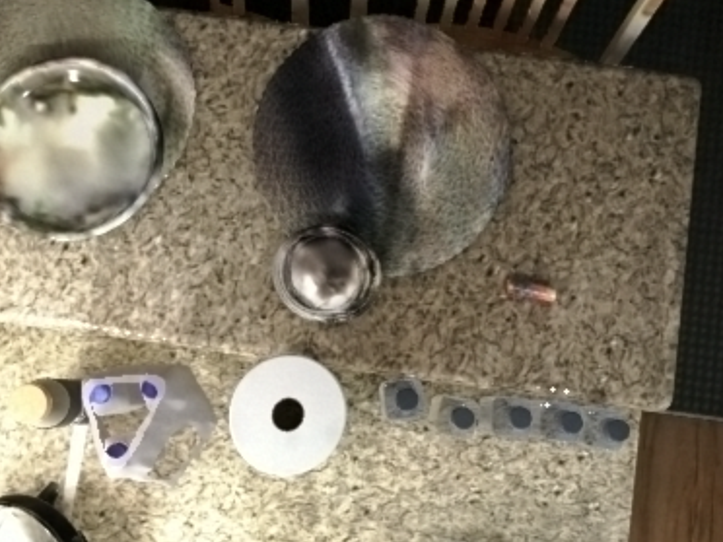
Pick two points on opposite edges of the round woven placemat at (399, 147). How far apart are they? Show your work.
True size ≈ 38.3 cm
Opposite edges: (263, 91), (504, 190)
Apparent size = √((504 − 263)² + (190 − 91)²) = 261 px
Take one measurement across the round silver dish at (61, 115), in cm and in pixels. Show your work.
True size ≈ 27.0 cm
Opposite edges: (68, 56), (68, 240)
Apparent size = 240 − 56 = 184 px
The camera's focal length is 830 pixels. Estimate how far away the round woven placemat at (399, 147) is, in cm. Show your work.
Depth = focal length × true size ÷ apparent size = 830 × 38.3 ÷ 261 = 121.8 cm
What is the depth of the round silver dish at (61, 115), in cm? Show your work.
Depth = focal length × true size ÷ apparent size = 830 × 27.0 ÷ 184 = 121.8 cm
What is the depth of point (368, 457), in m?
1.296
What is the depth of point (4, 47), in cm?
123.6
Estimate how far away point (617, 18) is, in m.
2.260
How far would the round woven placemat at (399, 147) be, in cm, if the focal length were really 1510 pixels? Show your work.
Depth = focal length × true size ÷ apparent size = 1510 × 38.3 ÷ 261 = 221.6 cm
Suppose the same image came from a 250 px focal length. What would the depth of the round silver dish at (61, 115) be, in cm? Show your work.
Depth = focal length × true size ÷ apparent size = 250 × 27.0 ÷ 184 = 36.7 cm
